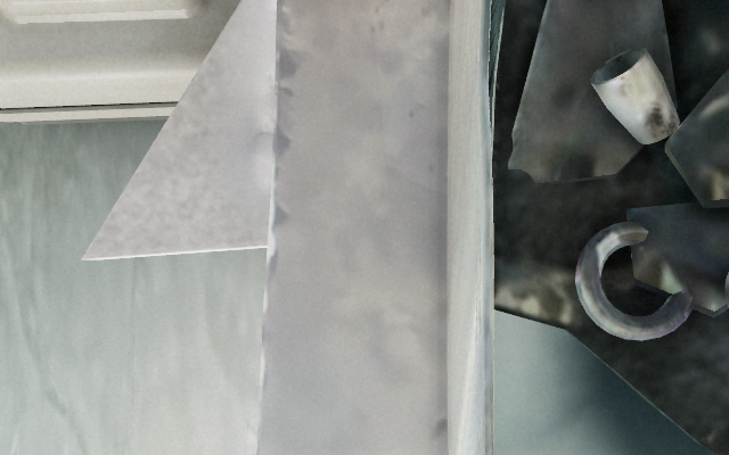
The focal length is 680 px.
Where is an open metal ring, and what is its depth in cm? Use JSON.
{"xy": [622, 236], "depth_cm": 16.7}
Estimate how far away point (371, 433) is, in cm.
27.4
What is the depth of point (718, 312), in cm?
16.4
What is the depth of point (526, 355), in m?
0.27
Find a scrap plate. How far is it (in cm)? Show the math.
Position in the image: (595, 121)
Endpoints: (523, 92), (675, 92)
Apparent span = 675 - 523 = 152 px
Physical span ≈ 3.9 cm
Depth = focal length · physical span / apparent span = 680 · 3.9 / 152 = 17.4 cm
